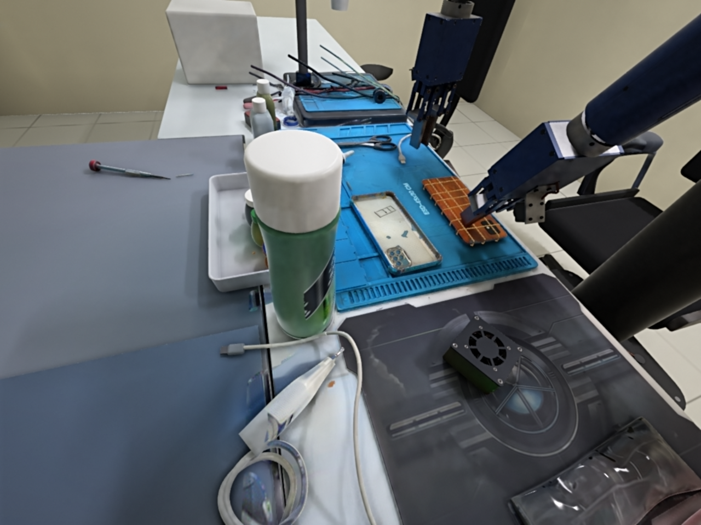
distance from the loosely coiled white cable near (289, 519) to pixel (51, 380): 257 mm.
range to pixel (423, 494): 237 mm.
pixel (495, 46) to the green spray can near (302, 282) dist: 1445 mm.
